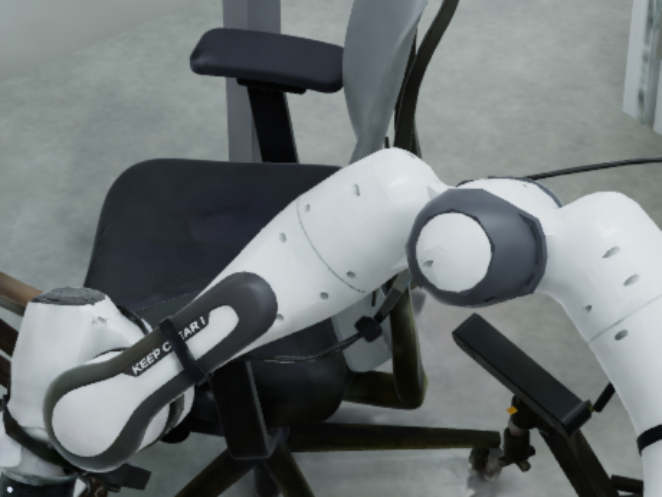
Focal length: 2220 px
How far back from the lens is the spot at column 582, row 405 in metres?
2.24 m
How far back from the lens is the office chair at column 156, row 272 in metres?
3.19 m
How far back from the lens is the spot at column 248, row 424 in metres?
2.99 m
